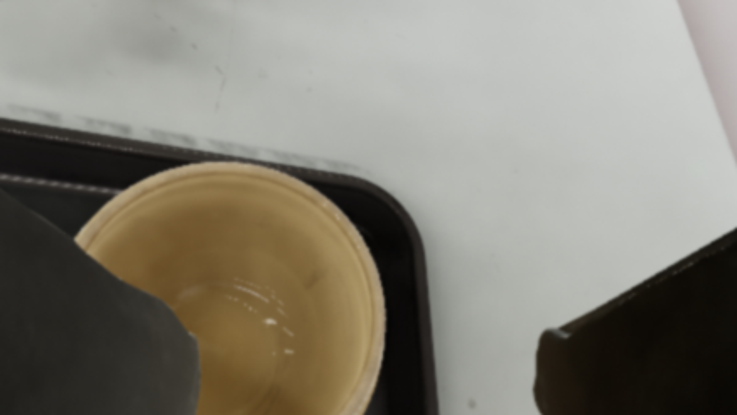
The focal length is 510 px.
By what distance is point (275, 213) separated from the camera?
7.46 inches

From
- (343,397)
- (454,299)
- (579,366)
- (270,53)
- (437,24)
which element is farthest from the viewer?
(437,24)

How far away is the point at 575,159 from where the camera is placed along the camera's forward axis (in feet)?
1.141

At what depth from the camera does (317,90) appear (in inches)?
11.63

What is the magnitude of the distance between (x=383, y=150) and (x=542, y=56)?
0.173 m

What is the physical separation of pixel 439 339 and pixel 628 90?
27.6 cm

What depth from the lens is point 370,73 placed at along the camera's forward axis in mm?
316

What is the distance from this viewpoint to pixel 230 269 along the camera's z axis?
8.50 inches

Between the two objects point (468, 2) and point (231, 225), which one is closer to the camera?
point (231, 225)

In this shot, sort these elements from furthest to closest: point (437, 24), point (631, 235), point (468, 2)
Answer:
point (468, 2) → point (437, 24) → point (631, 235)

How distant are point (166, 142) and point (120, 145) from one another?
0.037 metres

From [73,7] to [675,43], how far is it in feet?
1.564

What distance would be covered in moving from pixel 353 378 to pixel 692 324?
0.141 metres

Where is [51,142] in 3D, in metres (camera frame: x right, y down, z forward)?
(-0.128, -0.026, 0.203)

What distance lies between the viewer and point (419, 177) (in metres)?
0.293

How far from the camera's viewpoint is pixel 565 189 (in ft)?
1.087

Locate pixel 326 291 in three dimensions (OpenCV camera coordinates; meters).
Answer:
(-0.017, 0.033, 0.205)

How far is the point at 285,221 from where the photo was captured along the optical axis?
7.59 inches

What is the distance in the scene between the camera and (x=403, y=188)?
0.939 feet

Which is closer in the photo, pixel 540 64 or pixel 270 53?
pixel 270 53

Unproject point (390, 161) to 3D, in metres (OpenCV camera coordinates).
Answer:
(0.012, -0.026, 0.291)

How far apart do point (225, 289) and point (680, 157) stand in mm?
349

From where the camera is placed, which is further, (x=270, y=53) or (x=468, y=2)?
(x=468, y=2)
